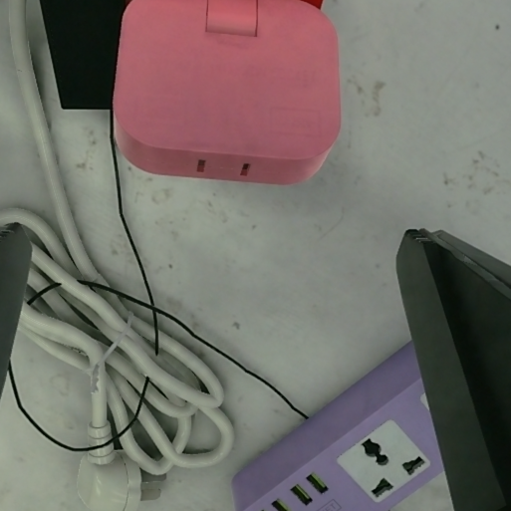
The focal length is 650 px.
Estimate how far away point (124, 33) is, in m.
0.189
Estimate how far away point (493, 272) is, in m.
0.115
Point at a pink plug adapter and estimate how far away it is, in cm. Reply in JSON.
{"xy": [256, 57], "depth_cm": 19.0}
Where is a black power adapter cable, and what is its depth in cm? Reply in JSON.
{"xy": [210, 346], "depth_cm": 32.0}
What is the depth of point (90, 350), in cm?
29.7
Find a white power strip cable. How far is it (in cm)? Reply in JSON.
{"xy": [48, 161], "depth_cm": 29.6}
